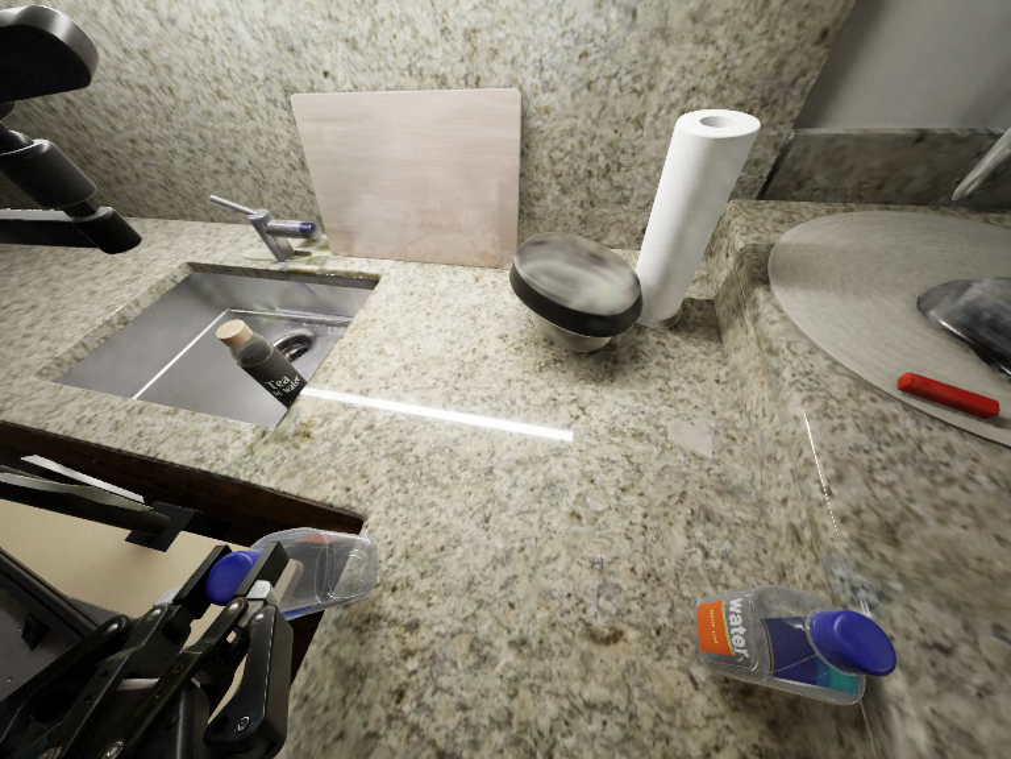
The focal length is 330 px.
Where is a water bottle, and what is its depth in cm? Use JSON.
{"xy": [732, 641], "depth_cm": 26.6}
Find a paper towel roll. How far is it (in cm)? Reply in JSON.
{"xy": [690, 219], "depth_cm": 44.2}
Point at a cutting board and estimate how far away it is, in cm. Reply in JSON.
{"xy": [424, 153], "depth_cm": 64.1}
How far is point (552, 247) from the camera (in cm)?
52.2
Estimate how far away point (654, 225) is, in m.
0.48
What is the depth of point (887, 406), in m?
0.35
